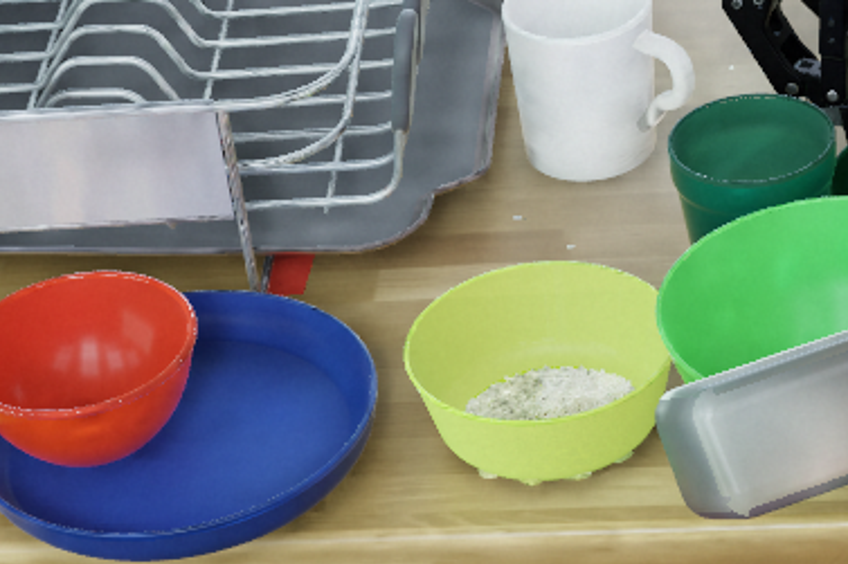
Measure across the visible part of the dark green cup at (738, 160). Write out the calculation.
True span ≈ 7.7 cm
Edges: (672, 184), (834, 126)
Span in the image = sqrt((834 - 672)^2 + (184 - 126)^2) = 172 px
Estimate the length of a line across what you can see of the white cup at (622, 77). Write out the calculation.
True span ≈ 8.9 cm
Edges: (517, 96), (692, 65)
Span in the image = sqrt((692 - 517)^2 + (96 - 65)^2) = 178 px
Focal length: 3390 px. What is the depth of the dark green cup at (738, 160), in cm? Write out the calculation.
Distance from the camera = focal length * true span / span in the image = 3390 * 7.7 / 172 = 151.8 cm
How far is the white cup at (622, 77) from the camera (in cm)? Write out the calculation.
Distance from the camera = focal length * true span / span in the image = 3390 * 8.9 / 178 = 169.5 cm
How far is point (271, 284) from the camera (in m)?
1.618
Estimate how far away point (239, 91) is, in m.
1.717
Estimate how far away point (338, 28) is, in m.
1.759
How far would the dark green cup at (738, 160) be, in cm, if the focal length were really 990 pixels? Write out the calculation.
Distance from the camera = focal length * true span / span in the image = 990 * 7.7 / 172 = 44.3 cm
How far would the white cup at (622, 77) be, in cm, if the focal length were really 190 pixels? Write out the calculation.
Distance from the camera = focal length * true span / span in the image = 190 * 8.9 / 178 = 9.5 cm
